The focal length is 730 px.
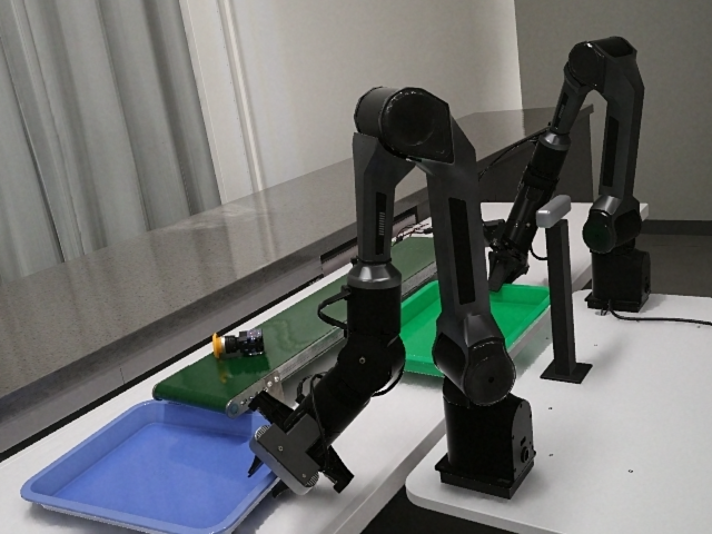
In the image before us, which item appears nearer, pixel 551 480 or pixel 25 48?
pixel 551 480

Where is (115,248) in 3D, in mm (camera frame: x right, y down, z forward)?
(-601, -46, 1823)

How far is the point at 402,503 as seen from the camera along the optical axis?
2.04 m

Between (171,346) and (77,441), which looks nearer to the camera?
(77,441)

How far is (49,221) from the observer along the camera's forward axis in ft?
5.74

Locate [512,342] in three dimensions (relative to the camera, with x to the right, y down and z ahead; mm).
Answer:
(229, 110, 1071)

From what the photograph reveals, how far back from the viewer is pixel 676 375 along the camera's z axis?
1.02m

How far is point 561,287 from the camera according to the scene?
101.1 cm

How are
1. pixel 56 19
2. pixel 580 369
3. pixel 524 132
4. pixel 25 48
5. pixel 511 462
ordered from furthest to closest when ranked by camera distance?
pixel 524 132 → pixel 56 19 → pixel 25 48 → pixel 580 369 → pixel 511 462

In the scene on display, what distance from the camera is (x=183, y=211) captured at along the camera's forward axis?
214.3cm

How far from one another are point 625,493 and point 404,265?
719mm

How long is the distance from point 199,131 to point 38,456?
1322mm

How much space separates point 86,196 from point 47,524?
111.7cm

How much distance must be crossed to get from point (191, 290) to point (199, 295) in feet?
0.13

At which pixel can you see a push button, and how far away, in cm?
[256,346], 110.8 cm

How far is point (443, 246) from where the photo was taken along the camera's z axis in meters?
0.76

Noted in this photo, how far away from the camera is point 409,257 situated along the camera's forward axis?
148.0 cm

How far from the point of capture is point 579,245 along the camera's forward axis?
1617 millimetres
